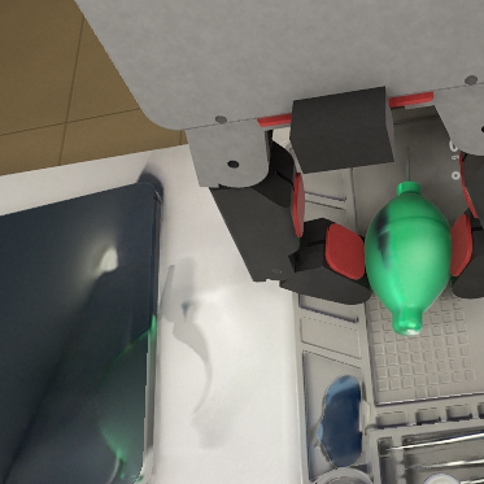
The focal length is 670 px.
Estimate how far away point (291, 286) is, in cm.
41.6
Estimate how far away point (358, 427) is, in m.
0.427
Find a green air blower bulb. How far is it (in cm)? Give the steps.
Location: (411, 244)
Endpoints: (364, 241), (451, 241)
Span in pixels = 451 - 364 = 87 px
Actual span ≈ 5.4 cm
Distance from the camera = focal length * actual span / span in pixels = 670 * 5.4 / 87 = 41.6 cm
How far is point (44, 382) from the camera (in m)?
0.485
